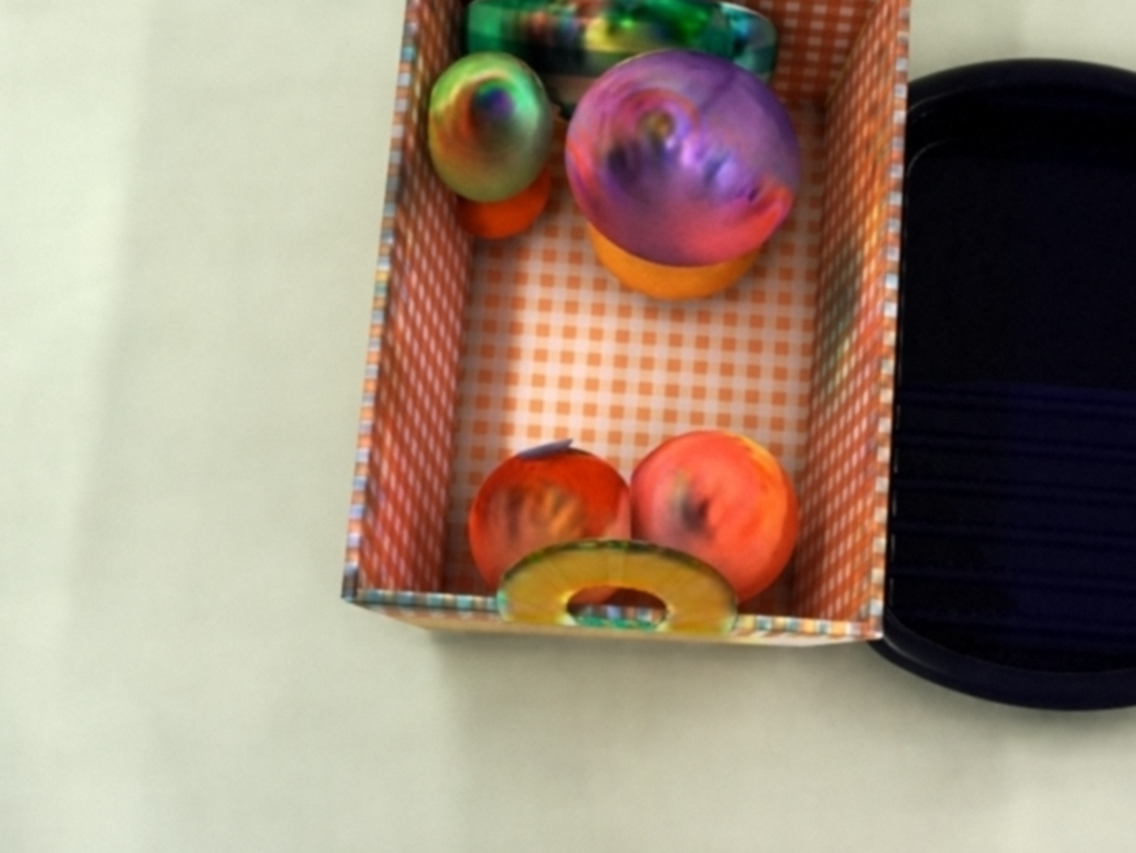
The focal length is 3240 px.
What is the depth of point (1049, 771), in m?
1.171
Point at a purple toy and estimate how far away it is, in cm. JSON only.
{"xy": [695, 164], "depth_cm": 111.1}
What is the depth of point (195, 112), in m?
1.244
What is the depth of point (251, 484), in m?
1.194
